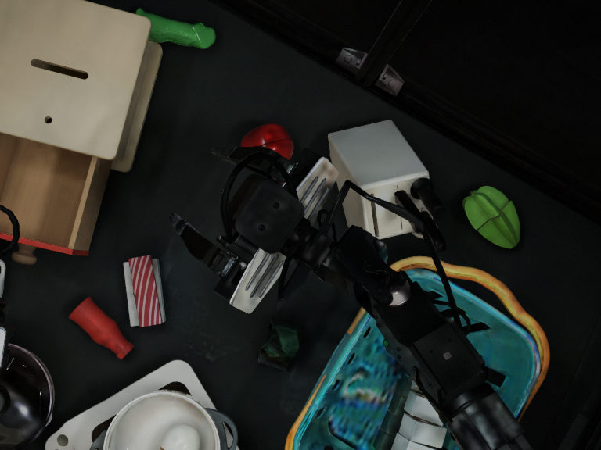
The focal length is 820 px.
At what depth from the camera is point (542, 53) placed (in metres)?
0.676

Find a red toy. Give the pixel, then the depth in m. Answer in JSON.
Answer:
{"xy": [112, 333], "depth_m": 0.886}

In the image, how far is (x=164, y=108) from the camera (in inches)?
36.62

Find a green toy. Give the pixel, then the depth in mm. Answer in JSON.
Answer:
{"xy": [487, 216], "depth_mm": 917}

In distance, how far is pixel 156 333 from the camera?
36.04 inches

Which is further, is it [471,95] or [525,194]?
[525,194]

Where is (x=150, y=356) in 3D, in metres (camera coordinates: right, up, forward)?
(-0.166, -0.146, 0.913)

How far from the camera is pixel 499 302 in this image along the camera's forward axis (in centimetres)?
94.7

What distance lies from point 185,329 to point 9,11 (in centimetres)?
37.9

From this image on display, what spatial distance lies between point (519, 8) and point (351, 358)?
45.3cm

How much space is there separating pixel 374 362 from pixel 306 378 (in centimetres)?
7.9

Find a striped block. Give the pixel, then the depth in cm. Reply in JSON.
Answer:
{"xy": [146, 298], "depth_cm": 88.4}

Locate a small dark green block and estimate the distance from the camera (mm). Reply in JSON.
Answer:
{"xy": [279, 332], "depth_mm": 891}

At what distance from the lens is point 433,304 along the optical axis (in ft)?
2.105

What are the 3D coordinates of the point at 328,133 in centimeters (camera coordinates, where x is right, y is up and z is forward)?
(3.2, 10.5, 94.3)

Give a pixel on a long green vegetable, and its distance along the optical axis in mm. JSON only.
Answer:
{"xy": [184, 33], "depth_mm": 906}

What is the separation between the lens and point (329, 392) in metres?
0.833

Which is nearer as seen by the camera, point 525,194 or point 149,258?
point 149,258

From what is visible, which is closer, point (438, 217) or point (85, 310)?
point (438, 217)

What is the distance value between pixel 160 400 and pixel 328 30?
439mm

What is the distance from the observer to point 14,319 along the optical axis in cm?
90.4

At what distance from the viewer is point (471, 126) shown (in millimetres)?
959
